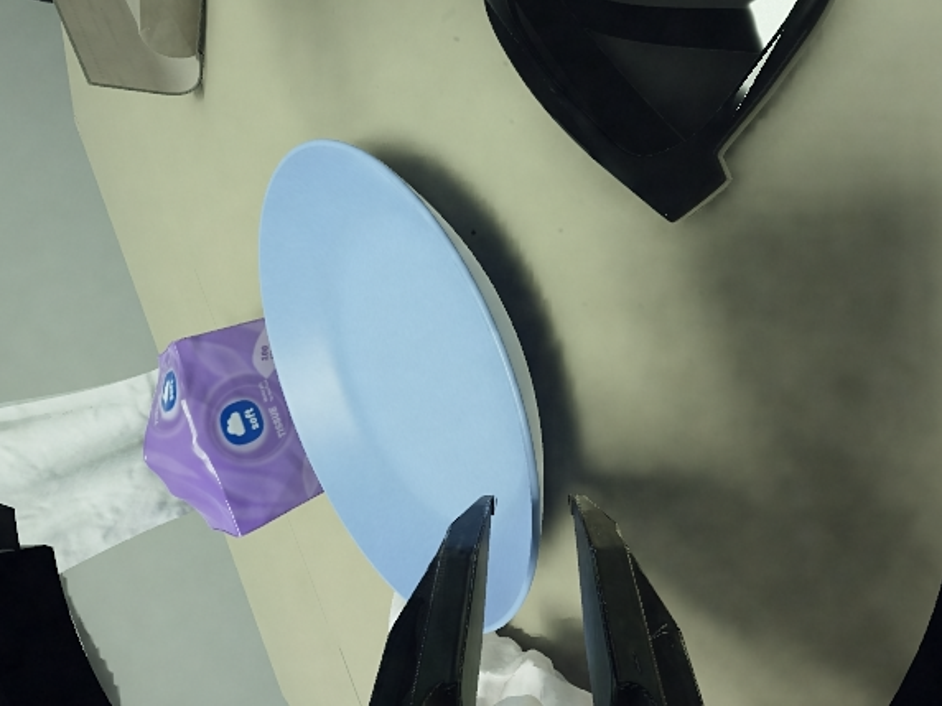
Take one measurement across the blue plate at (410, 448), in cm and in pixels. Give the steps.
Actual size ≈ 17.3 cm
Edge pixels: (325, 138), (489, 631)
Apparent size = √((489 − 325)² + (631 − 138)²) = 520 px
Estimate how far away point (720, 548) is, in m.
0.113
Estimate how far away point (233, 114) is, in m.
0.270
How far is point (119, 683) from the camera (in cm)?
101.0
